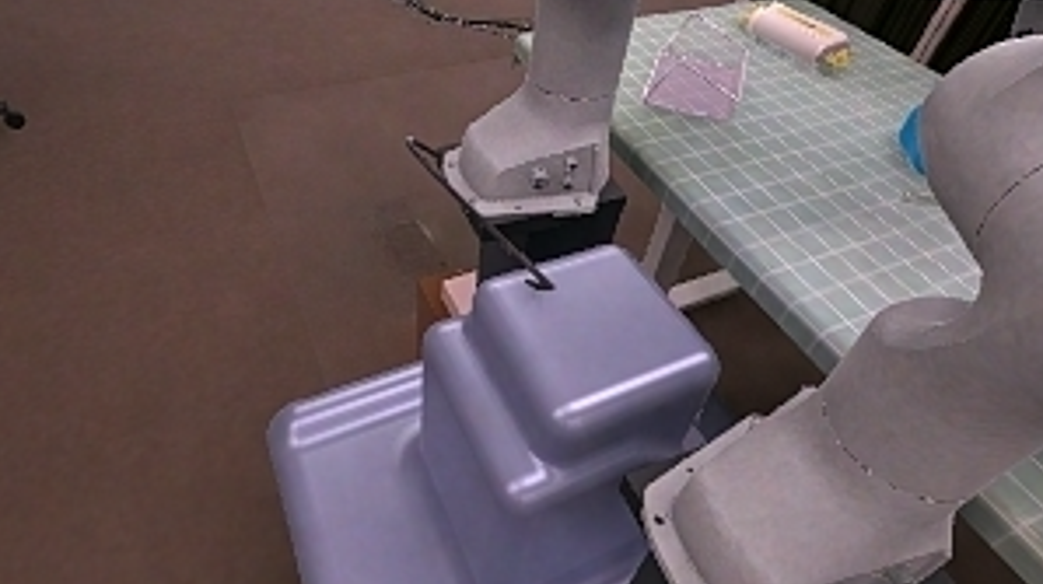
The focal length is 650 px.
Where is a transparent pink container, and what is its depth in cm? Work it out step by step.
Location: (719, 75)
Edge pixels: (658, 54), (741, 81)
Span in pixels = sqrt((741 - 658)^2 + (81 - 54)^2) = 87 px
Actual span: about 15.4 cm
Distance from the camera = focal length * actual span / span in pixels = 650 * 15.4 / 87 = 115.1 cm
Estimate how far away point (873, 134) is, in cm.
103.6
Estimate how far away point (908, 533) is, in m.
0.434
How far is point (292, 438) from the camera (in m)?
0.958
